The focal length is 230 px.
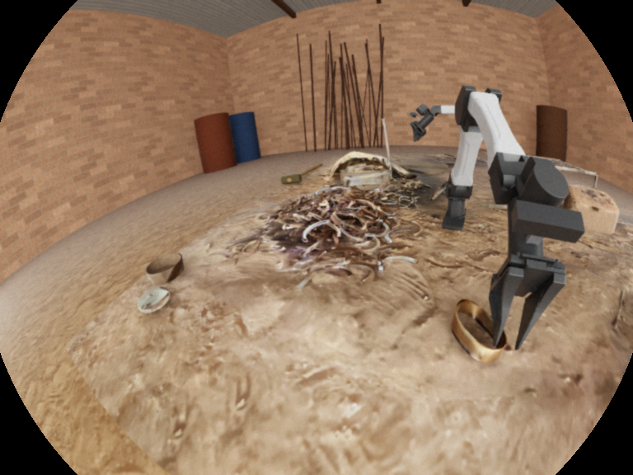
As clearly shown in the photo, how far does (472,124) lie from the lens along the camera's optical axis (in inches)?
16.29

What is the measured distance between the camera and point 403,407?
0.217m

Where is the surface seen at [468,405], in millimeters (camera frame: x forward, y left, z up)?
(192, -190, -210)

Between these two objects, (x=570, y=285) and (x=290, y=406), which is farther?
(x=570, y=285)

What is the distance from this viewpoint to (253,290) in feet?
1.460

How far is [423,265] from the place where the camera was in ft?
1.586

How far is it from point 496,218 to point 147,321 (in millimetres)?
1112

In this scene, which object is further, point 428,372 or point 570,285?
point 570,285

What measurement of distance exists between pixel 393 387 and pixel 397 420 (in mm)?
47

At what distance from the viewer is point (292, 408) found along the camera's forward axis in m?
0.237

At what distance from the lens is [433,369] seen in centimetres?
25.5

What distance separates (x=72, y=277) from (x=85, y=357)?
0.688 metres

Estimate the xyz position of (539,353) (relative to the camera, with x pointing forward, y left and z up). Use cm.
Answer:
(20.6, -34.4, -17.9)

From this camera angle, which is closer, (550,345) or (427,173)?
(550,345)

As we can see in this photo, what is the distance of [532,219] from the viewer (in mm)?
162

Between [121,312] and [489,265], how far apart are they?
92.1 cm

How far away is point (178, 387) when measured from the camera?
26.3cm
